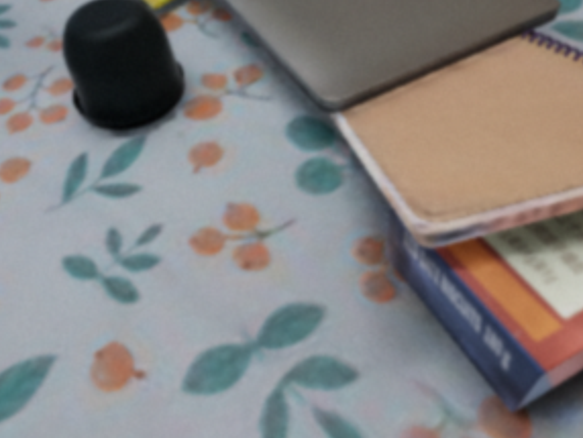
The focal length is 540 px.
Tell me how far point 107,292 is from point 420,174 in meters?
0.184

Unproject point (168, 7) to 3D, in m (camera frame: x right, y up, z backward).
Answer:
(-0.113, 0.195, -0.486)

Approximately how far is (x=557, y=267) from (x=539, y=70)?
14.3cm

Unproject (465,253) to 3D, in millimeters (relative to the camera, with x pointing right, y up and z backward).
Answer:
(79, -15, -250)

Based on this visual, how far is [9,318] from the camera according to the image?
0.978 ft

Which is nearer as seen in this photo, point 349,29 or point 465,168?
point 465,168

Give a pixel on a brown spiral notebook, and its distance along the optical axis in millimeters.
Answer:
(559, 104), 291 millimeters

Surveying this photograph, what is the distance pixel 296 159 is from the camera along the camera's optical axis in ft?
1.173

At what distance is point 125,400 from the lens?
26.6 cm

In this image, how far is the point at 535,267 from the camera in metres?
0.243

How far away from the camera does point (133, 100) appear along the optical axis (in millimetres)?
369

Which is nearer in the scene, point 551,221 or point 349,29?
point 551,221

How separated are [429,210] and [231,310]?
0.391 feet

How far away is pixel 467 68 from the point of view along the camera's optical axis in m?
0.349

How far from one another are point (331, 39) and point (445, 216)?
0.180m

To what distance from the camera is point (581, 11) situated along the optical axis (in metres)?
0.432

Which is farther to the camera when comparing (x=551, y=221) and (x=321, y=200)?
(x=321, y=200)

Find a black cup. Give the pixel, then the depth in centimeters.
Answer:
(117,58), 34.5 centimeters

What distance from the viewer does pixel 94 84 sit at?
0.357 m
